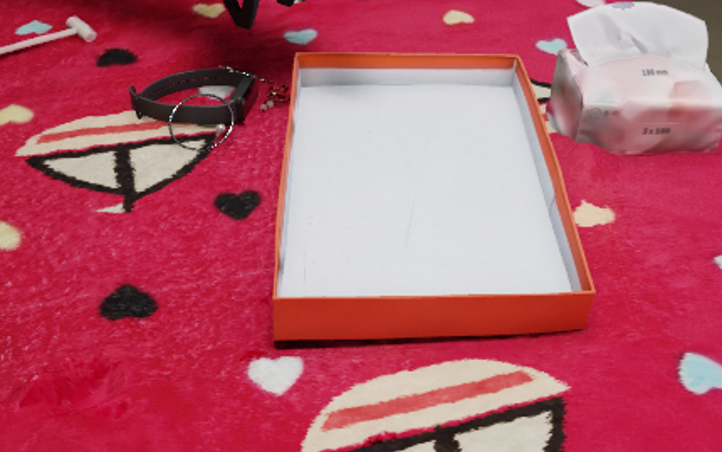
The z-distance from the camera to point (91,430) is 49.9 centimetres.
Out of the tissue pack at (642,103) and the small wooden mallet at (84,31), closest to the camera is the tissue pack.
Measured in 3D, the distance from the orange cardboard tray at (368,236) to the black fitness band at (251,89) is 19.3 centimetres.
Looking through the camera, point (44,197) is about 66.5 centimetres away.
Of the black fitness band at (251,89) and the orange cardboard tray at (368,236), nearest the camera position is the orange cardboard tray.
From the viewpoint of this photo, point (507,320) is 54.3 centimetres away.
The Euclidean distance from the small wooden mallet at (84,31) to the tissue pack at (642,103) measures 49.7 centimetres.
